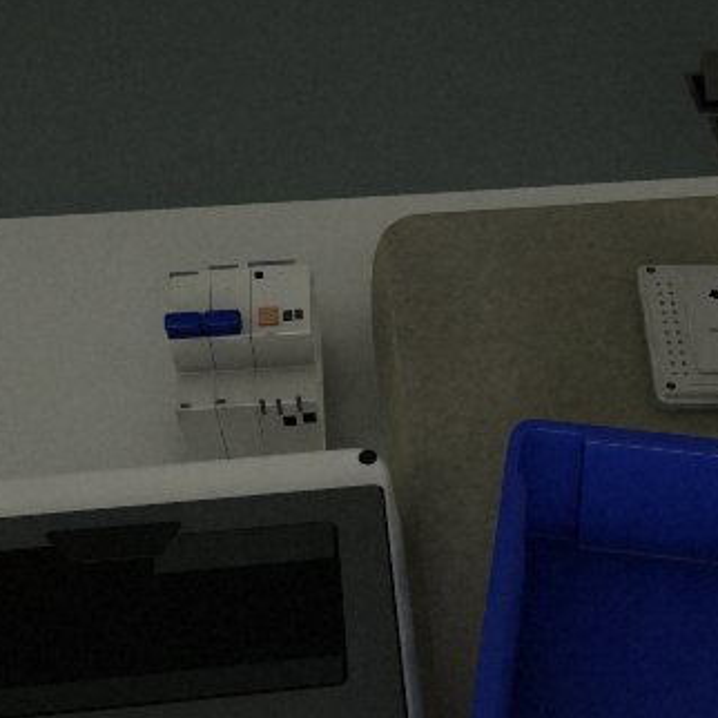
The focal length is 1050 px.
Q1. Can you tell me which is farther away, the white circuit breaker at (230, 398) or the white distribution box at (137, 672)?
A1. the white circuit breaker

Q2. How far does pixel (705, 413) lie from the point of view of this shot?
A2. 44.2 cm

Q3. how far away is pixel (438, 94) from the camera in this shot
A3. 193.8 cm

